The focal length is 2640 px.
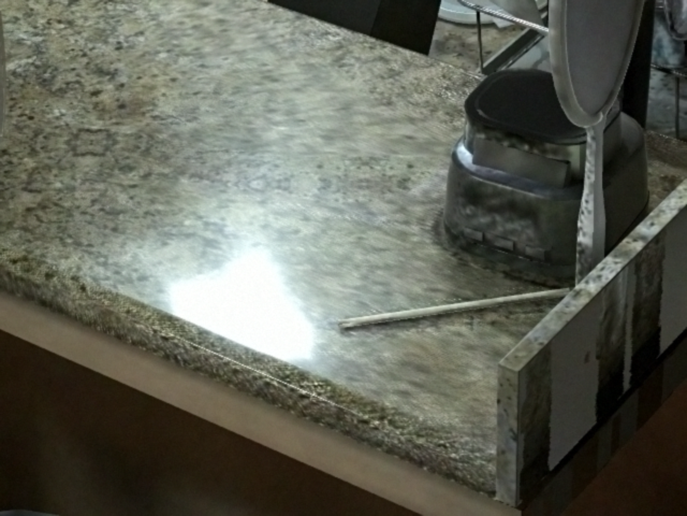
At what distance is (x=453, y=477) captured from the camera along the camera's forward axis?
7.037ft

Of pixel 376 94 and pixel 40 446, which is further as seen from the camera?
pixel 40 446

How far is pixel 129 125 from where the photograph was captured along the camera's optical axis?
99.42 inches

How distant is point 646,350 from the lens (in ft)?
7.47

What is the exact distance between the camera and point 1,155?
2489 mm

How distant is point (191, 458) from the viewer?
310.9cm

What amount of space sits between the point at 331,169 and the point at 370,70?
0.17m

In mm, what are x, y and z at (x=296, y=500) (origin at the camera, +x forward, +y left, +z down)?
(3032, 54, 278)

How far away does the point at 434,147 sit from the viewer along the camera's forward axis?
8.143 feet

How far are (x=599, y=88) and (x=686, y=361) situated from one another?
0.36m

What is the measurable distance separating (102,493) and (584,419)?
1197 mm

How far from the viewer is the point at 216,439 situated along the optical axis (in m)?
3.06

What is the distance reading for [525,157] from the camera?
2.29m

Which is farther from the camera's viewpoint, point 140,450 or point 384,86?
point 140,450

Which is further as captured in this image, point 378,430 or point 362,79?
point 362,79

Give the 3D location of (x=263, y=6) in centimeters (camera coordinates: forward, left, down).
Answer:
(269.7, 8.2, -25.6)

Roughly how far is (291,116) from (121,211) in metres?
0.21

